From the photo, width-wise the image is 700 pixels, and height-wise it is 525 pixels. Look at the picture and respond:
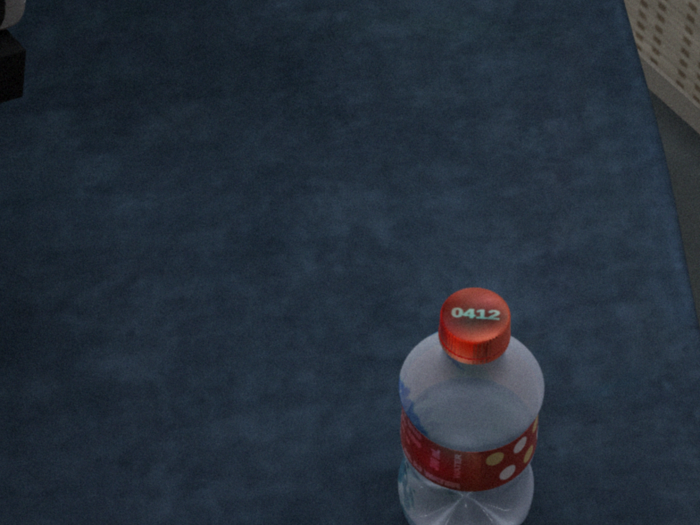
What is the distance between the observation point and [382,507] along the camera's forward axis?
99.4 cm

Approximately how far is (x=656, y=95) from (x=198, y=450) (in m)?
1.143

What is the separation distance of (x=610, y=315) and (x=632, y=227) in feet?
0.196

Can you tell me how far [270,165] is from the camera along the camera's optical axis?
1128 millimetres

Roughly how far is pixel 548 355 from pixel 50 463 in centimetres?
25.2

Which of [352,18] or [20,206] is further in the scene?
[352,18]

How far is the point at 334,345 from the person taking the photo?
1053 mm

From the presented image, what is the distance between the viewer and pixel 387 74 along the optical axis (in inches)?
46.00

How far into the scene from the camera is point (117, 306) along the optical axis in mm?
1070

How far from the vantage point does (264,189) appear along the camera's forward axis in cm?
111.8

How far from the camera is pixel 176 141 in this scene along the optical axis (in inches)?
44.88

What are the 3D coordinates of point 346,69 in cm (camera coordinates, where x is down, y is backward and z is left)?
(-10.8, -117.1, 0.2)

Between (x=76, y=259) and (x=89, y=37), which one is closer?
(x=76, y=259)

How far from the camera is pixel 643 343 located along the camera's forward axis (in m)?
1.051

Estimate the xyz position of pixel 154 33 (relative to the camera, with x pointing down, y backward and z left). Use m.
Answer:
(-0.130, -1.191, 0.111)

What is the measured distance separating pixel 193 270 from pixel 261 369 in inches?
2.88

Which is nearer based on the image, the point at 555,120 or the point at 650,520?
the point at 650,520
